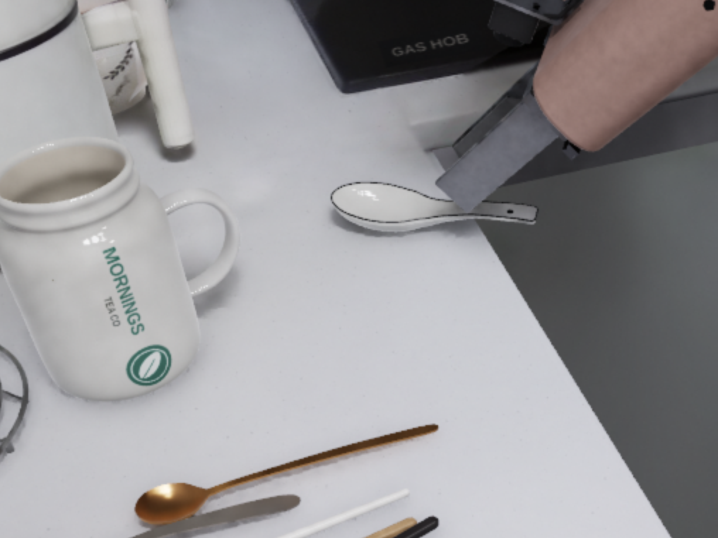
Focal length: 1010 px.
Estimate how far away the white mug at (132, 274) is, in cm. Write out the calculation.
True size ≈ 12.8 cm
Edge pixels: (71, 137), (178, 376)
Size in the image = √((178 - 71)² + (376 - 137)²) = 262 px
Distance from the camera = focal length × true size / size in the image = 1010 × 12.8 / 262 = 49.3 cm
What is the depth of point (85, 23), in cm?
62.1
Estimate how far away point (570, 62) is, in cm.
47.0
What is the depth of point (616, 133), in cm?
49.0
